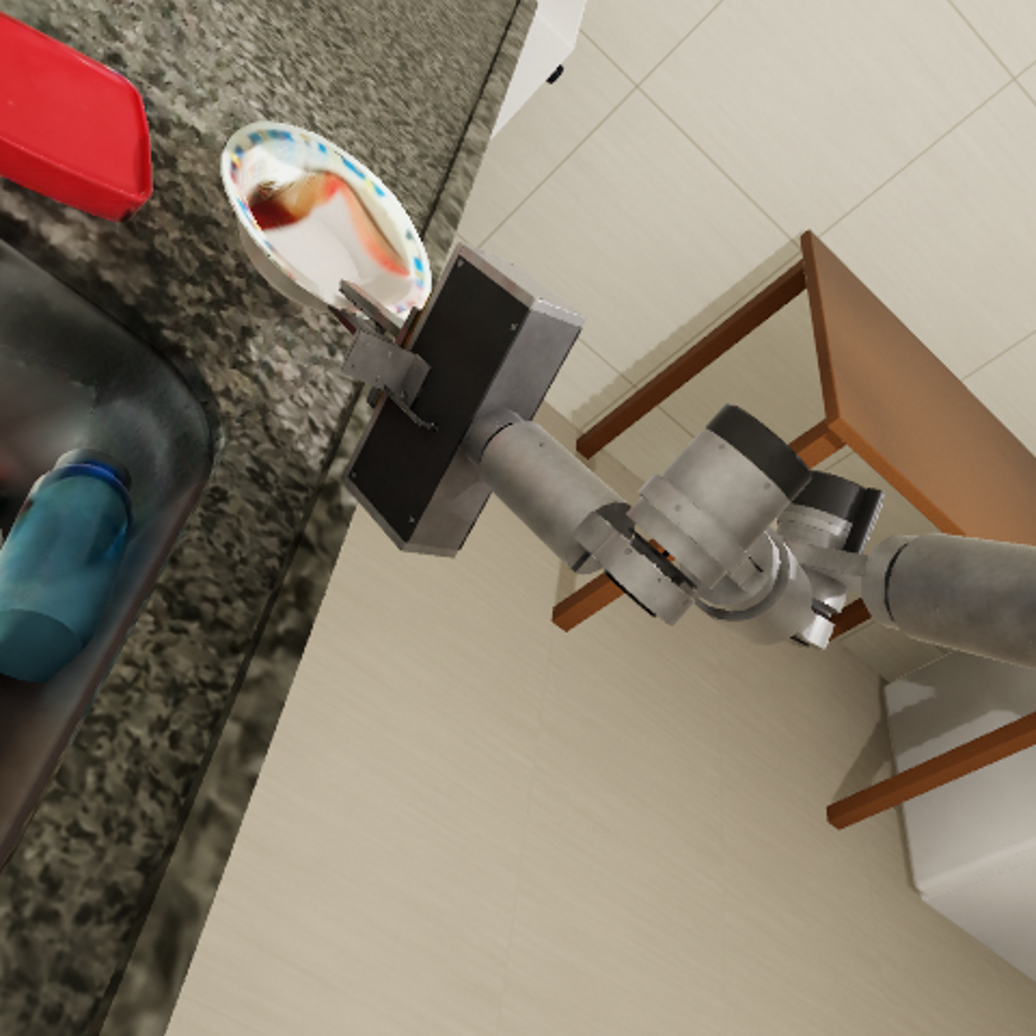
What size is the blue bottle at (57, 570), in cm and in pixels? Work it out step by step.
Real size: about 13.5 cm
Endpoints: (9, 675), (103, 470)
Size in pixels = sqrt((103 - 9)^2 + (675 - 470)^2) = 226 px
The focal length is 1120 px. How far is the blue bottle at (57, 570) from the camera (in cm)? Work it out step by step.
Distance from the camera = focal length * real size / size in pixels = 1120 * 13.5 / 226 = 66.9 cm
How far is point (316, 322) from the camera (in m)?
0.816
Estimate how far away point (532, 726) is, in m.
2.121
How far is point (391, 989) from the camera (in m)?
1.608
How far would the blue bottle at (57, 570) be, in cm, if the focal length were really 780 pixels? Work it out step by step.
Distance from the camera = focal length * real size / size in pixels = 780 * 13.5 / 226 = 46.6 cm
